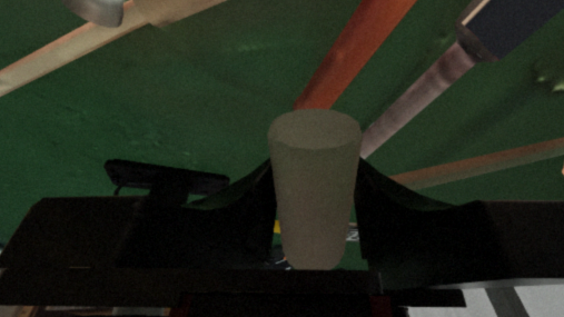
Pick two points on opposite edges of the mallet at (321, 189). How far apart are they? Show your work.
Physical size: about 4.5 cm
Opposite edges: (275, 189), (353, 189)
Size in pixels = 353 - 275 = 78 px
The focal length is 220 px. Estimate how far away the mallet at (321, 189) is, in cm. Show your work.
Distance from the camera = focal length * physical size / size in pixels = 220 * 4.5 / 78 = 12.7 cm
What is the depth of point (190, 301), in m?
0.031
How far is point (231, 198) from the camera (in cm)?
8.4
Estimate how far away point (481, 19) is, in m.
0.204
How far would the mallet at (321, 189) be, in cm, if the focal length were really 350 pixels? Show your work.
Distance from the camera = focal length * physical size / size in pixels = 350 * 4.5 / 78 = 20.2 cm
